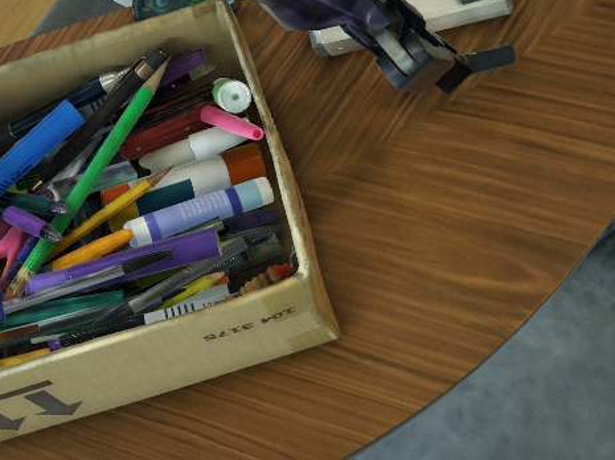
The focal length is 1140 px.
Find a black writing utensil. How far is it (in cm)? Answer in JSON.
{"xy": [152, 61], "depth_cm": 70.8}
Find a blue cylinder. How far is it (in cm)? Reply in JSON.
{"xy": [35, 148], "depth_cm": 70.3}
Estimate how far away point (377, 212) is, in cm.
72.7
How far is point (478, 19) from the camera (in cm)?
77.6
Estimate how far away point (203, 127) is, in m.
0.73
